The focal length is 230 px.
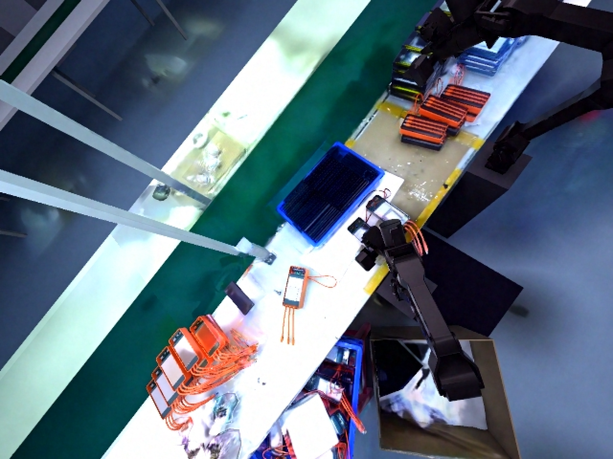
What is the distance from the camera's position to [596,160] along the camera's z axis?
1.322 m

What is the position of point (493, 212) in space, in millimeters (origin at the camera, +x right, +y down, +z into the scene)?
(1153, -103, 1404)

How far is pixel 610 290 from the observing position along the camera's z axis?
1162 millimetres

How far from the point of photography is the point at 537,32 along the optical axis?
442 millimetres

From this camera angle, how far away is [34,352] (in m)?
1.203

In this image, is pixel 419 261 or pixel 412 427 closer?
pixel 419 261

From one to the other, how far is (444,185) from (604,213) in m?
1.217

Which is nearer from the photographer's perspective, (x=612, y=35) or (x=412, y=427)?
(x=612, y=35)

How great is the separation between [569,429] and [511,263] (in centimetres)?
79.1

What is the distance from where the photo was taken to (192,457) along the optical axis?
0.822 m

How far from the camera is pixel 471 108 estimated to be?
812mm

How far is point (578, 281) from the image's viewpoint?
1.206 meters

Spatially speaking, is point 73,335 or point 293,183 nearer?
point 293,183

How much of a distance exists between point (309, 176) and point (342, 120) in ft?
1.091

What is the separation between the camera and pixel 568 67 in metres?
1.497

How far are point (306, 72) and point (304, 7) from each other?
0.482m

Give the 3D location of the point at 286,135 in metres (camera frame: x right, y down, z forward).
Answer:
(-0.094, -0.453, 1.094)
